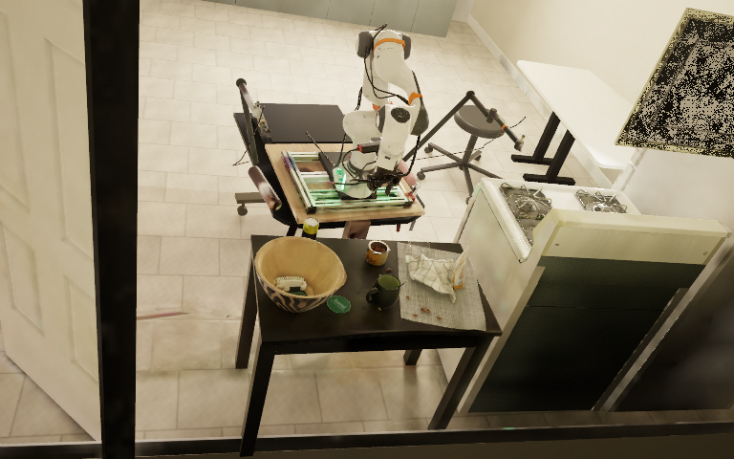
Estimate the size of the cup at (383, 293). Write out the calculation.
Actual size ≈ 12.8 cm
Endpoints: (376, 305), (395, 276)
Size in pixels = √((395 - 376)² + (305 - 276)²) = 35 px
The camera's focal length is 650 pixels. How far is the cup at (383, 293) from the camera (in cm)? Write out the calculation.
Depth = focal length · actual size / size in pixels = 650 · 12.8 / 35 = 237.7 cm
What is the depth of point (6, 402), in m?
2.56
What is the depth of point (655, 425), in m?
3.11
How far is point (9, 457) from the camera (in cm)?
236.2
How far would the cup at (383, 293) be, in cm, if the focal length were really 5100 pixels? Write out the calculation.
Depth = focal length · actual size / size in pixels = 5100 · 12.8 / 35 = 1865.1 cm
